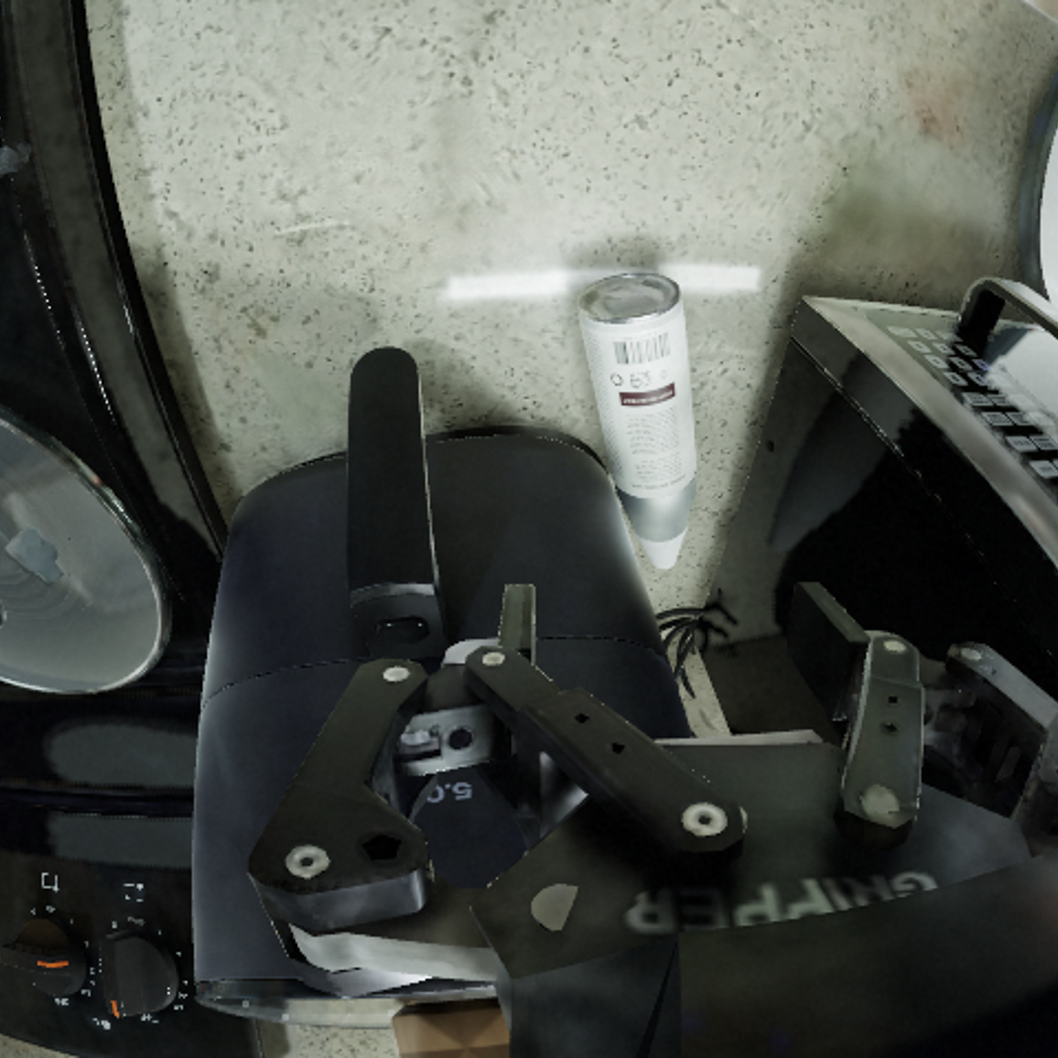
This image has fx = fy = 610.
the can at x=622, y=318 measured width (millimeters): 50
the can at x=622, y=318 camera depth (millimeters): 273
